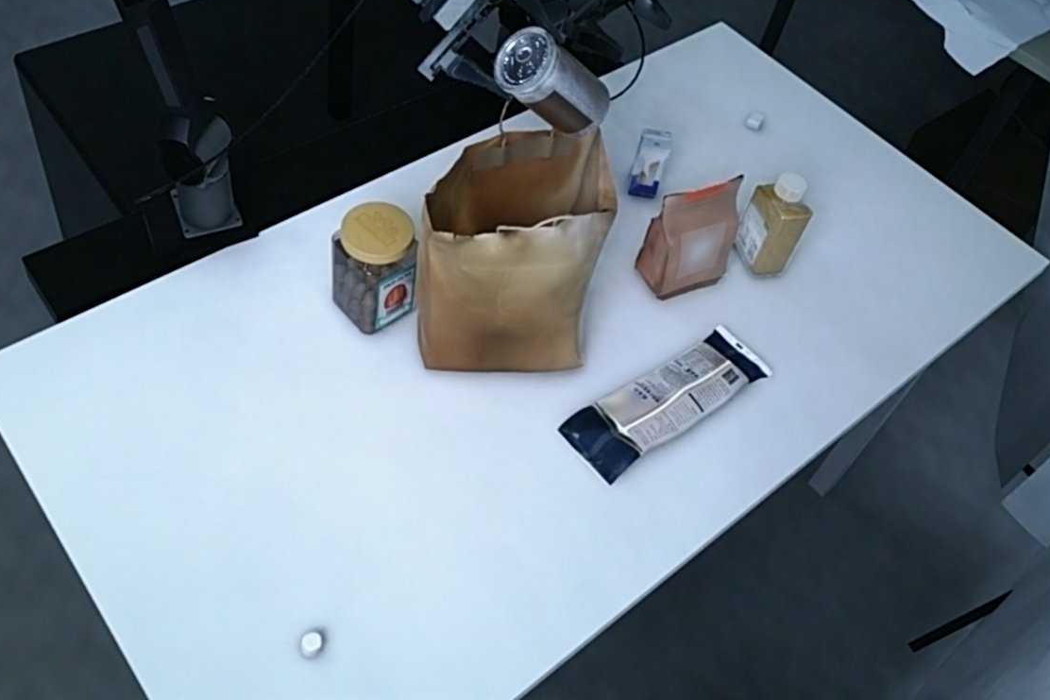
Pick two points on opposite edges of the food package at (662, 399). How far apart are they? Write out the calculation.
Real size ≈ 8.7 cm
Endpoints: (646, 376), (685, 431)
Size in the image = √((685 - 646)² + (431 - 376)²) = 67 px
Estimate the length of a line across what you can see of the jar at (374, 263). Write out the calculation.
Real size ≈ 17.8 cm
Endpoints: (374, 201), (374, 334)
Size in the image = 334 - 201 = 133 px
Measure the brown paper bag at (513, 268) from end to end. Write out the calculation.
Real size ≈ 31.1 cm
Endpoints: (504, 371), (527, 130)
Size in the image = √((527 - 504)² + (371 - 130)²) = 242 px
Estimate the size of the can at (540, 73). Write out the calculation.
Real size ≈ 13.7 cm
Endpoints: (504, 43), (600, 123)
Size in the image = √((600 - 504)² + (123 - 43)²) = 125 px
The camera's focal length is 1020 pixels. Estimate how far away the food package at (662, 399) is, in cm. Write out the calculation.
Distance from the camera = focal length × real size / size in the image = 1020 × 8.7 / 67 = 132.4 cm
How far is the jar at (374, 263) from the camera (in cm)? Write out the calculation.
Distance from the camera = focal length × real size / size in the image = 1020 × 17.8 / 133 = 136.5 cm
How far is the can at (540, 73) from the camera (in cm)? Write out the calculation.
Distance from the camera = focal length × real size / size in the image = 1020 × 13.7 / 125 = 111.8 cm
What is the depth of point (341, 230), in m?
1.260
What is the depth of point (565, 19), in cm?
164.0
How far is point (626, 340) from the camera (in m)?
1.394
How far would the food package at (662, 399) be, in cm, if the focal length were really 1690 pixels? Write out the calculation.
Distance from the camera = focal length × real size / size in the image = 1690 × 8.7 / 67 = 219.4 cm
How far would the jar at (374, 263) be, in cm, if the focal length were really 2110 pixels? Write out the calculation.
Distance from the camera = focal length × real size / size in the image = 2110 × 17.8 / 133 = 282.4 cm
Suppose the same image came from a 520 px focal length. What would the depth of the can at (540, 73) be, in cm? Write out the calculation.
Distance from the camera = focal length × real size / size in the image = 520 × 13.7 / 125 = 57.0 cm
